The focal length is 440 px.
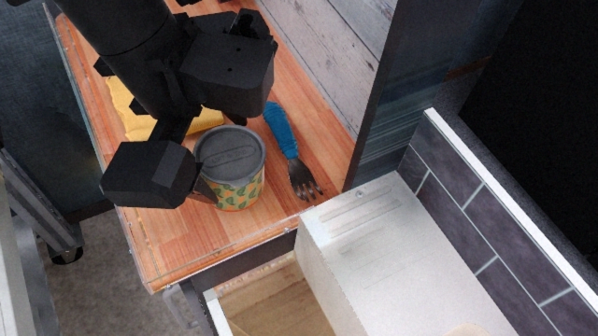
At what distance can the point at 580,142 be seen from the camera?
2.868 feet

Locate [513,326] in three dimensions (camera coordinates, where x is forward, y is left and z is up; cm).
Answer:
(37.0, -18.1, -13.3)

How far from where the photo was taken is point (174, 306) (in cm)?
54.7

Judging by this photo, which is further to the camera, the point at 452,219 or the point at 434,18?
the point at 452,219

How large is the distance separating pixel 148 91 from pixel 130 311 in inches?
27.83

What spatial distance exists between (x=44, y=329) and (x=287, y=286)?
44.5 centimetres

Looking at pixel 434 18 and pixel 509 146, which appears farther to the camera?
pixel 509 146

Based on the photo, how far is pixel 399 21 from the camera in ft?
0.88

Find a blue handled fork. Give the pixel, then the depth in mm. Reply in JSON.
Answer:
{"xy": [277, 121], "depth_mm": 477}

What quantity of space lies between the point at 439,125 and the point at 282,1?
271 millimetres

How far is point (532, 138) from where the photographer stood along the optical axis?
97.8 centimetres

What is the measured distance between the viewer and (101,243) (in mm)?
952

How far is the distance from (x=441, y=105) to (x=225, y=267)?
974 millimetres

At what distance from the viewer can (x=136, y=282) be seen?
91.2cm

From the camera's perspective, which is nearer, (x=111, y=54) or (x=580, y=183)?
(x=111, y=54)

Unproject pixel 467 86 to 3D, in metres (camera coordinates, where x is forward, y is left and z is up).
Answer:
(1.295, -0.497, 0.241)

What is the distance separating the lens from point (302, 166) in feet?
1.52

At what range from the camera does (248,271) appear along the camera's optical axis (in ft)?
1.59
